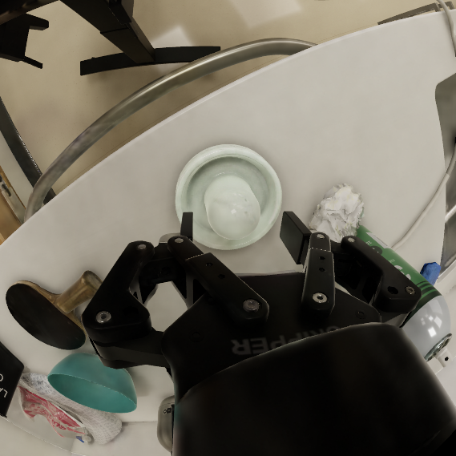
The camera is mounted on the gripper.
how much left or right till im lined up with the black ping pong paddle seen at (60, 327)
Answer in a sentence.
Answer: The off-center distance of the black ping pong paddle from the gripper centerline is 25 centimeters left.
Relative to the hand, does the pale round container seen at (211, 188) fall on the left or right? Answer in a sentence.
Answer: To reach the pale round container, the hand has to go left.
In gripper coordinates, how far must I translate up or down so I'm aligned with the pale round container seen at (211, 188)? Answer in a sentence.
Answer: The gripper's vertical error to the pale round container seen at (211, 188), expressed in its own frame, is 1 centimeter up.
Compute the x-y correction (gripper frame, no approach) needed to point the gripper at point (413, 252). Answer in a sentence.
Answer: The sideways and vertical offset from the gripper's axis to point (413, 252) is 32 centimeters right and 10 centimeters down.
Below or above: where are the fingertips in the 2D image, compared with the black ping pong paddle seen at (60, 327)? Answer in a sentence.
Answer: In the 2D image, the fingertips are above the black ping pong paddle seen at (60, 327).
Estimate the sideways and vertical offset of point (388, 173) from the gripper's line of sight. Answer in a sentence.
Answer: To point right at point (388, 173), I need to shift 20 centimeters right and 3 centimeters up.
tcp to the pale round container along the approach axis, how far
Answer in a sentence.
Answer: The fingertips would come level with the pale round container after a forward move of 4 centimeters.
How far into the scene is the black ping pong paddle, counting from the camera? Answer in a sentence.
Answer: The camera sees the black ping pong paddle at a depth of 29 centimeters.
